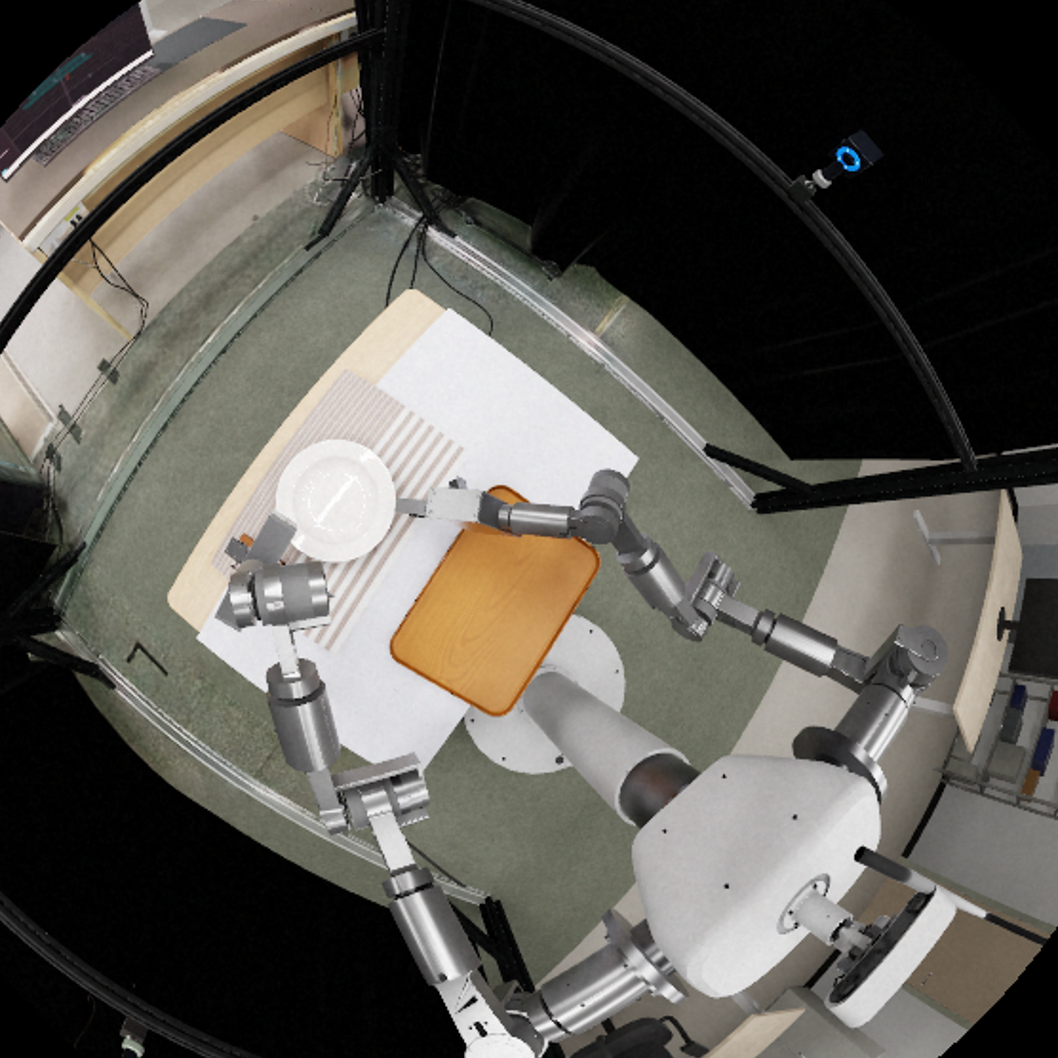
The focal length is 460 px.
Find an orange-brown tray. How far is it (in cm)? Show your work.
Location: (505, 632)
Edge pixels: (436, 567), (555, 642)
Apparent size = sqrt((555 - 436)^2 + (642 - 567)^2) = 141 px
Physical size ≈ 26.6 cm
Distance = focal length * physical size / apparent size = 460 * 26.6 / 141 = 86.8 cm
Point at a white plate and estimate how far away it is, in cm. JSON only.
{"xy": [347, 503], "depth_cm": 76.4}
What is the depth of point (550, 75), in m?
0.775
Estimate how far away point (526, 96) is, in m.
0.898
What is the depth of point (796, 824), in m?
0.378
